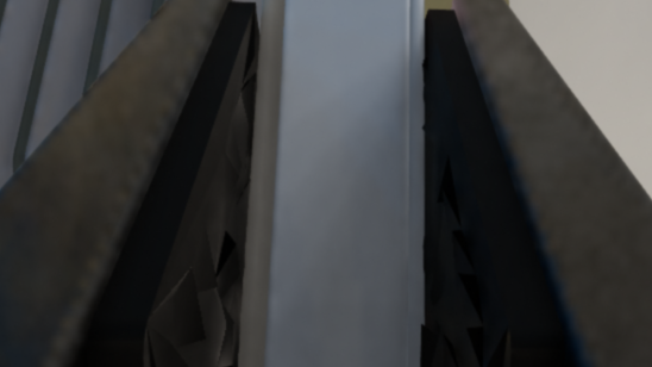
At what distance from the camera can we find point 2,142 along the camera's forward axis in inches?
8.10

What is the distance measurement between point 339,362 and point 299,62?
0.069 feet

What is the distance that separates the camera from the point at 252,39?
0.224ft

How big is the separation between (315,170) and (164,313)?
28 mm

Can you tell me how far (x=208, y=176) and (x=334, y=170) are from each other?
1.8 cm

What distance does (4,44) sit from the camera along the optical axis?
21.7 cm

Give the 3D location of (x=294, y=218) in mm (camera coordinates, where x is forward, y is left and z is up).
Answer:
(64, 2, -2)

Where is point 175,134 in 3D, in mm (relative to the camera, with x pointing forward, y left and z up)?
(50, 8, 3)

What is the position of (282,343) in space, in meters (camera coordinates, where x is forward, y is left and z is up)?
(0.061, 0.003, -0.010)

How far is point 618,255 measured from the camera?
38 millimetres

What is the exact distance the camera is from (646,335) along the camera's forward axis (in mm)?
33

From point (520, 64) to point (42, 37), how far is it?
0.174 metres

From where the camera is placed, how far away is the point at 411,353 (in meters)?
0.061

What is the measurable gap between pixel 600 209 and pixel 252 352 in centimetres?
2.9

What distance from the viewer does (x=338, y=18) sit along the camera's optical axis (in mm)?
69

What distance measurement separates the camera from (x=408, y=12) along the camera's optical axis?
69 millimetres

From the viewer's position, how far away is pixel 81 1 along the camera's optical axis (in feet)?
0.714
